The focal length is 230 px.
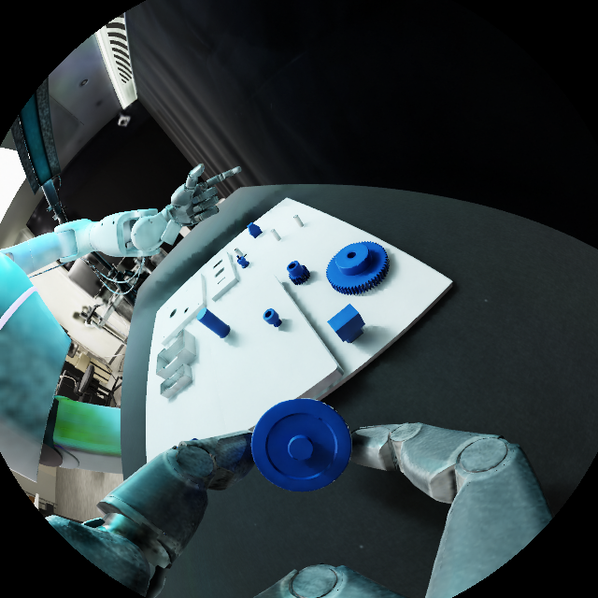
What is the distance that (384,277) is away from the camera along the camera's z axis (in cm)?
19.6

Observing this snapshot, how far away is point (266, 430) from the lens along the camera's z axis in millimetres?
67

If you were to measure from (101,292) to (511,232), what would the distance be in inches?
82.24

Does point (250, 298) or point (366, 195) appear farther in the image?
point (366, 195)

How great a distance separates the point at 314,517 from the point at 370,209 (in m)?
0.33

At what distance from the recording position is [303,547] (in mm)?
91

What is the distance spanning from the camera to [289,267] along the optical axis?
0.24 meters

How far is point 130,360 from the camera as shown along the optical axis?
415 mm

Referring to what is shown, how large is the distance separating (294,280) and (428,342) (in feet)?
0.49

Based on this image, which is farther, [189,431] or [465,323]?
[189,431]

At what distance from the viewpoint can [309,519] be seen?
4.14 inches

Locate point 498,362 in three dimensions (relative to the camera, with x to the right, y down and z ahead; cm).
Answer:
(13.1, 4.1, 10.8)

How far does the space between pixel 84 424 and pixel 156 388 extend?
32.4cm

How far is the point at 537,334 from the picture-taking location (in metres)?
0.10

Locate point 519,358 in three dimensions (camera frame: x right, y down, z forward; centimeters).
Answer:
(14.5, 3.9, 10.0)

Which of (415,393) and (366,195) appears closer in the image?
(415,393)

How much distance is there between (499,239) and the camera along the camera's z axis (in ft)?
0.50
